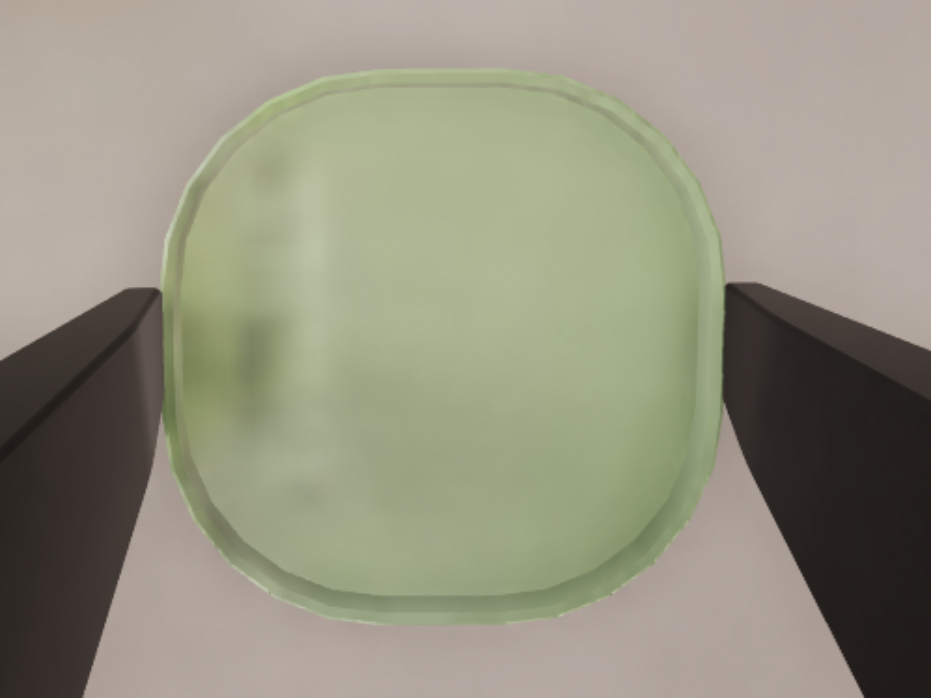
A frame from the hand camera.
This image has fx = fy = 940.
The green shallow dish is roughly 6.7 cm across.
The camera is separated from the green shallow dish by 11.5 cm.
